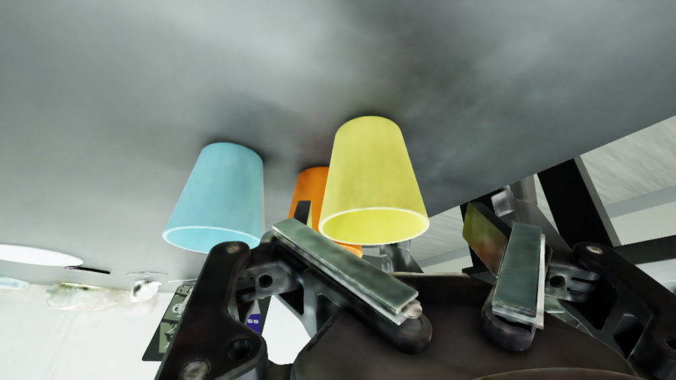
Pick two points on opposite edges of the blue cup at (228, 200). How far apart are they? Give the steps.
Actual span ≈ 10.4 cm
Edges: (204, 253), (252, 150)
Span in pixels = √((252 - 204)² + (253 - 150)²) = 114 px
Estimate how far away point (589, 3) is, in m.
0.148
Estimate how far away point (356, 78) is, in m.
0.191
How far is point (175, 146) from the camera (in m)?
0.260
